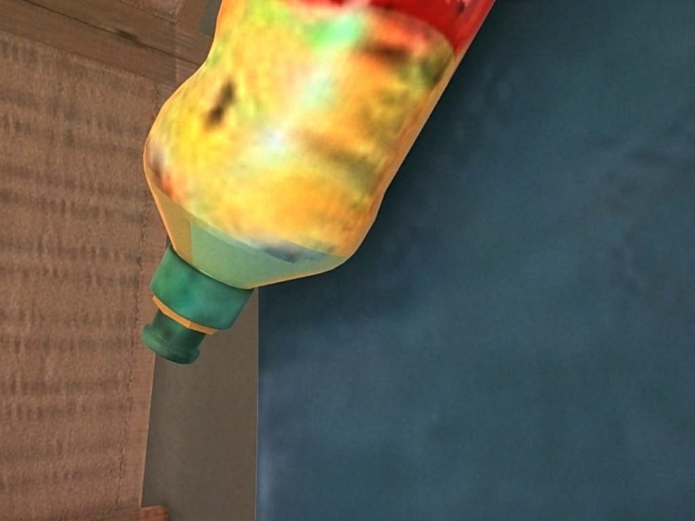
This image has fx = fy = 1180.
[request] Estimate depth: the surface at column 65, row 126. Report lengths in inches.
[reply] Approx. 43.3 inches
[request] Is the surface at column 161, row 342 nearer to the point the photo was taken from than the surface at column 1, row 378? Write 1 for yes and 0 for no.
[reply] 1
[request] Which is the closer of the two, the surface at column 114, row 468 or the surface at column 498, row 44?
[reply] The surface at column 498, row 44
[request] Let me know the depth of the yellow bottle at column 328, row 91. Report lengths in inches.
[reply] Approx. 10.7 inches
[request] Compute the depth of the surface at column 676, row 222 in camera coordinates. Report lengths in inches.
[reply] Approx. 11.2 inches
